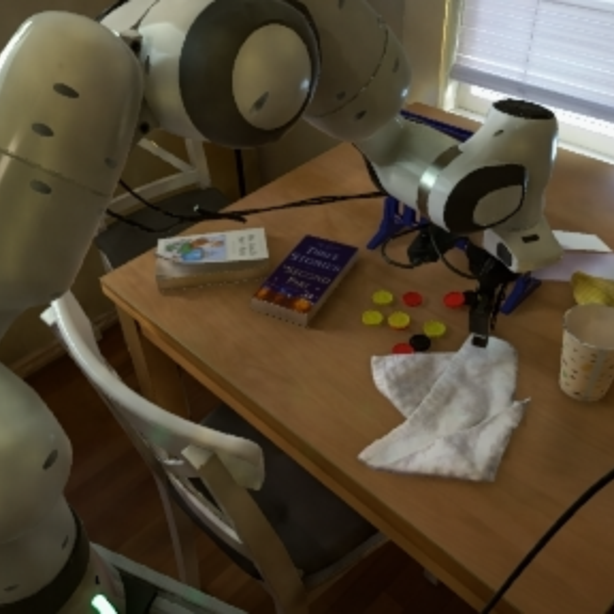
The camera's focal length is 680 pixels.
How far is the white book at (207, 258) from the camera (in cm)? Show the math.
Actual size ≈ 19.9 cm
Endpoints: (155, 265), (268, 252)
Size in the image = √((268 − 155)² + (265 − 252)²) = 114 px
Distance from the camera = focal length × actual size / size in the image = 680 × 19.9 / 114 = 118.7 cm
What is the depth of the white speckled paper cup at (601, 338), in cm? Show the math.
Actual size ≈ 12.7 cm
Endpoints: (598, 400), (603, 304)
Size in the image = √((603 − 598)² + (400 − 304)²) = 96 px
Distance from the camera = focal length × actual size / size in the image = 680 × 12.7 / 96 = 90.0 cm
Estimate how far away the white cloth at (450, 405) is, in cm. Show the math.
Actual size ≈ 18.0 cm
Endpoints: (386, 397), (524, 415)
Size in the image = √((524 − 386)² + (415 − 397)²) = 139 px
Distance from the camera = focal length × actual size / size in the image = 680 × 18.0 / 139 = 88.1 cm
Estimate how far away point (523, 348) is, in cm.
98.7
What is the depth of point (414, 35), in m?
1.568
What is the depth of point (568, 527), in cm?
77.3
